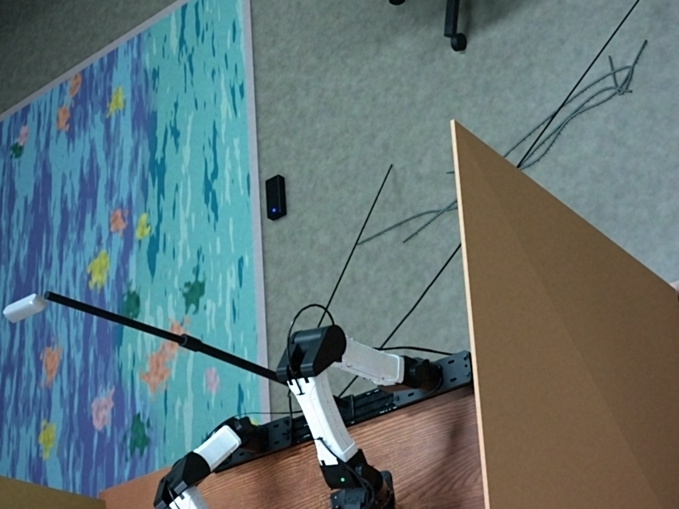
| estimated depth of the power brick at (276, 209) | 4.29 metres |
| farther from viewpoint the point at (439, 378) vs the point at (562, 185) | the point at (562, 185) |
| depth to the point at (526, 61) | 3.83 metres |
| range to the point at (240, 225) | 4.42 metres |
| depth reading for the point at (472, 27) | 4.02 metres |
